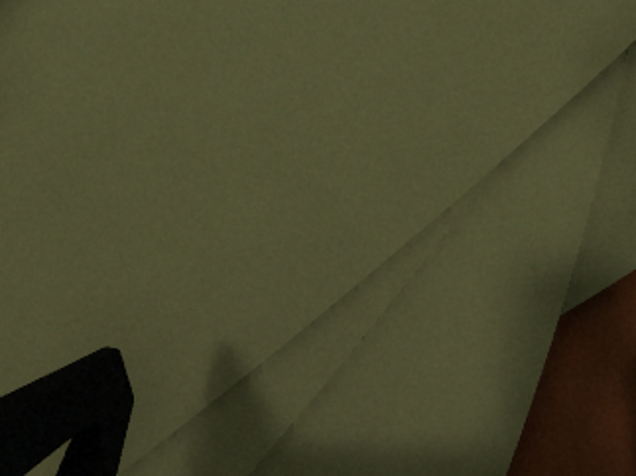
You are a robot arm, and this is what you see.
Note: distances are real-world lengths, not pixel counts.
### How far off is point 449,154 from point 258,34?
approx. 62 millimeters

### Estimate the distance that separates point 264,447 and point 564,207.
approx. 97 millimeters

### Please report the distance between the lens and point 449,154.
approx. 155 millimeters

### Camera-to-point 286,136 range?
approx. 160 millimeters

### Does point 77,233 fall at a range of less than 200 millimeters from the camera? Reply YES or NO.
YES

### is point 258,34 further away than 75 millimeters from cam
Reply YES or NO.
YES

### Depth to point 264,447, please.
approx. 151 millimeters

